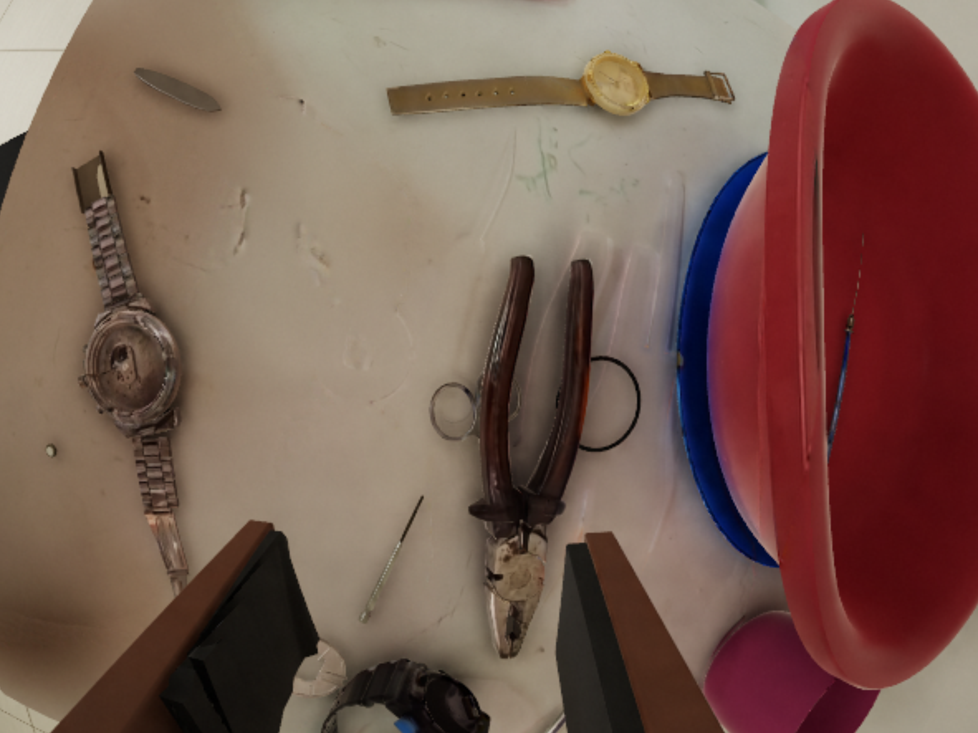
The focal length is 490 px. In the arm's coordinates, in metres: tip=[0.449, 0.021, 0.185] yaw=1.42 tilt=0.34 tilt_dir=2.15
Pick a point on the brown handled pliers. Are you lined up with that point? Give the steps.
Brown handled pliers: at (495, 508)
Going straight down, the gripper lands at: (384, 444)
Offset right in the image ≈ 0.044 m
Offset up in the image ≈ -0.026 m
Image right, in the arm's axes = (cos(yaw), sin(yaw)) = (cos(1.42), sin(1.42)) = (0.150, 0.989)
Image up, in the arm's axes = (-sin(yaw), cos(yaw)) = (-0.989, 0.150)
Move = offset right × image right + offset up × image up = 0.044 × (0.150, 0.989) + (-0.026) × (-0.989, 0.150) = (0.032, 0.040) m
Target = tip + move = (0.449, 0.021) + (0.032, 0.040) = (0.481, 0.061) m
Distance to move = √(0.032² + 0.040²) = 0.051 m
Lined up (within 0.02 m)? 0.051 ≥ 0.02, so no
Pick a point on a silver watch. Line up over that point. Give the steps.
Silver watch: at (143, 386)
Going straight down, the gripper lands at: (384, 444)
Offset right in the image ≈ -0.109 m
Offset up in the image ≈ 0.023 m
Image right, in the arm's axes = (cos(yaw), sin(yaw)) = (cos(1.42), sin(1.42)) = (0.150, 0.989)
Image up, in the arm's axes = (-sin(yaw), cos(yaw)) = (-0.989, 0.150)
Move = offset right × image right + offset up × image up = -0.109 × (0.150, 0.989) + 0.023 × (-0.989, 0.150) = (-0.039, -0.104) m
Target = tip + move = (0.449, 0.021) + (-0.039, -0.104) = (0.410, -0.083) m
Distance to move = √((-0.039)² + (-0.104)²) = 0.111 m
Lined up before moving (within 0.02 m)? 0.111 ≥ 0.02, so no
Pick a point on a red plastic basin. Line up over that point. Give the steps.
Red plastic basin: at (872, 556)
Going straight down, the gripper lands at: (384, 444)
Offset right in the image ≈ 0.295 m
Offset up in the image ≈ -0.099 m
Image right, in the arm's axes = (cos(yaw), sin(yaw)) = (cos(1.42), sin(1.42)) = (0.150, 0.989)
Image up, in the arm's axes = (-sin(yaw), cos(yaw)) = (-0.989, 0.150)
Move = offset right × image right + offset up × image up = 0.295 × (0.150, 0.989) + (-0.099) × (-0.989, 0.150) = (0.142, 0.277) m
Target = tip + move = (0.449, 0.021) + (0.142, 0.277) = (0.591, 0.298) m
Distance to move = √(0.142² + 0.277²) = 0.311 m
Lined up before moving (within 0.02 m)? 0.311 ≥ 0.02, so no
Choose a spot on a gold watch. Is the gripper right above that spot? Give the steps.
Gold watch: at (613, 71)
Going straight down, the gripper lands at: (384, 444)
Offset right in the image ≈ 0.114 m
Offset up in the image ≈ 0.192 m
Image right, in the arm's axes = (cos(yaw), sin(yaw)) = (cos(1.42), sin(1.42)) = (0.150, 0.989)
Image up, in the arm's axes = (-sin(yaw), cos(yaw)) = (-0.989, 0.150)
Move = offset right × image right + offset up × image up = 0.114 × (0.150, 0.989) + 0.192 × (-0.989, 0.150) = (-0.173, 0.142) m
Target = tip + move = (0.449, 0.021) + (-0.173, 0.142) = (0.276, 0.163) m
Distance to move = √((-0.173)² + 0.142²) = 0.224 m
Lined up (within 0.02 m)? 0.224 ≥ 0.02, so no
